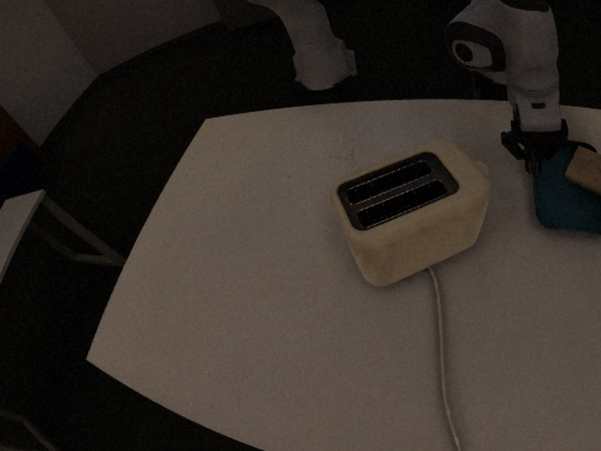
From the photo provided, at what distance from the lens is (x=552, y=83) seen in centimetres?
33.4

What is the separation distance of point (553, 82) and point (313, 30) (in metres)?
0.572

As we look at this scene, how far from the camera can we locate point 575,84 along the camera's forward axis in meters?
1.537

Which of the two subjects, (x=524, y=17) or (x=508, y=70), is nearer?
(x=524, y=17)

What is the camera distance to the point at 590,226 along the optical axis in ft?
1.389

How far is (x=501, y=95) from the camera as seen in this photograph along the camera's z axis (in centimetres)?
67.3

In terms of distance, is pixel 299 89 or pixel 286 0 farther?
pixel 299 89

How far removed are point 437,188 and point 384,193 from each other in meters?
0.082

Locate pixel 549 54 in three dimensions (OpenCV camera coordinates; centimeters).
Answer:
(32.7, -22.5, 30.1)

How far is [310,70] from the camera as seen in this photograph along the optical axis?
80.7 centimetres

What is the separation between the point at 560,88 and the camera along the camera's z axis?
5.123 feet

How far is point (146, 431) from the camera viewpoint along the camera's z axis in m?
1.247

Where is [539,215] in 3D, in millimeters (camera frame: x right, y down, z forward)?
(427, -16, 476)

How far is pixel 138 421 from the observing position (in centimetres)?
129.0

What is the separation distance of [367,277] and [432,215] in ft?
0.507

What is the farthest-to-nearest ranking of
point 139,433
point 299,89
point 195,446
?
1. point 139,433
2. point 195,446
3. point 299,89

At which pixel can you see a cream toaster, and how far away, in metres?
(427,211), 0.393 metres

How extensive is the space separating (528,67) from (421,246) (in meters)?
0.298
